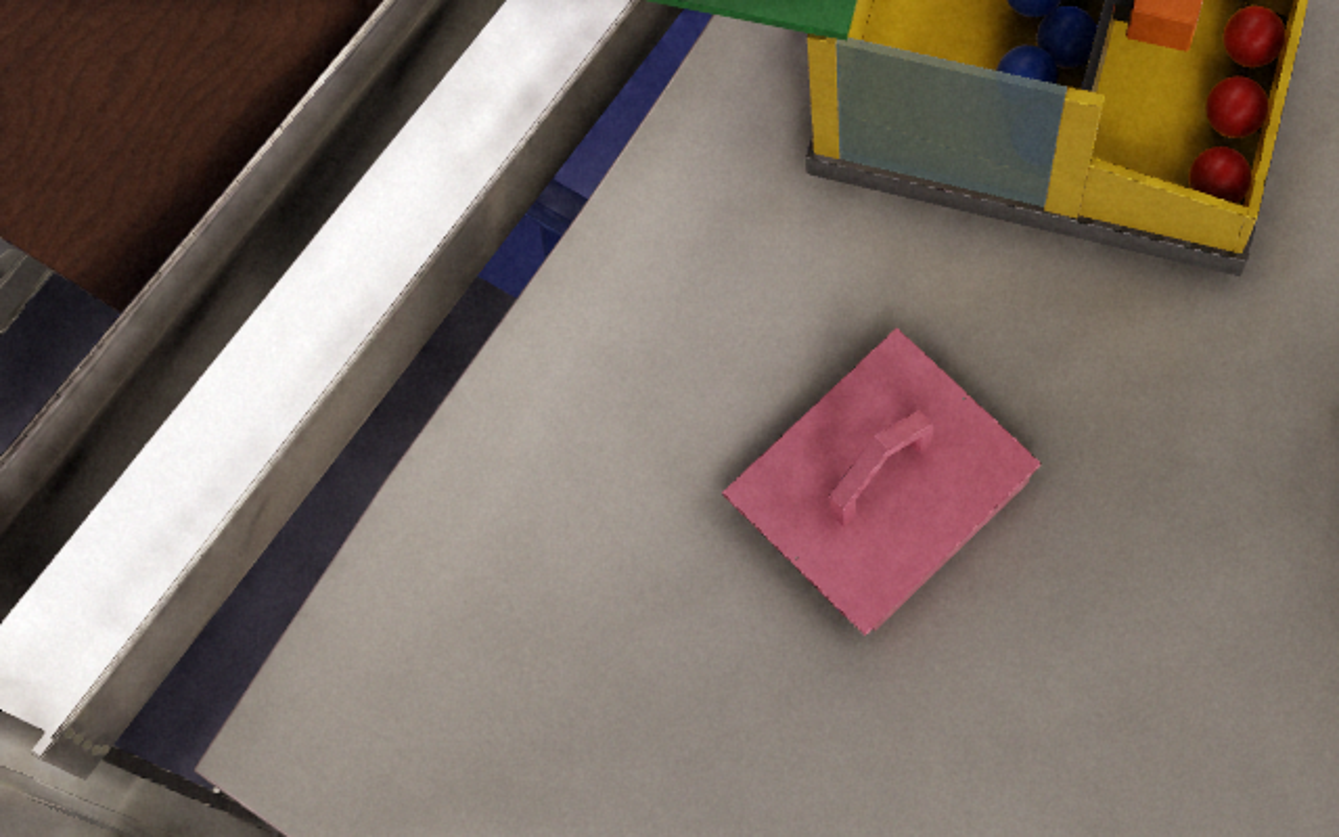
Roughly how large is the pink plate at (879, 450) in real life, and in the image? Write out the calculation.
True span ≈ 7.3 cm
Endpoints: (793, 566), (970, 395)
Apparent span = √((970 - 793)² + (566 - 395)²) = 246 px
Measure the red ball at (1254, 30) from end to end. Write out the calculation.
True span ≈ 1.7 cm
Endpoints: (1254, 6), (1254, 66)
Apparent span = 66 - 6 = 60 px
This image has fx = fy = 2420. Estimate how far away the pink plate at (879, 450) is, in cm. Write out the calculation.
Distance from the camera = focal length · true span / apparent span = 2420 · 7.3 / 246 = 71.8 cm
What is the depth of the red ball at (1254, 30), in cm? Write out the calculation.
Distance from the camera = focal length · true span / apparent span = 2420 · 1.7 / 60 = 68.6 cm
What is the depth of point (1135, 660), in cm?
69.1
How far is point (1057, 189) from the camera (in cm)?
69.9
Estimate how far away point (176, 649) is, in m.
0.678
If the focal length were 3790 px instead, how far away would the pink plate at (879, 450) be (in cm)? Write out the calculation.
Distance from the camera = focal length · true span / apparent span = 3790 · 7.3 / 246 = 112.5 cm
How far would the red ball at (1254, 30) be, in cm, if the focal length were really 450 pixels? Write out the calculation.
Distance from the camera = focal length · true span / apparent span = 450 · 1.7 / 60 = 12.8 cm
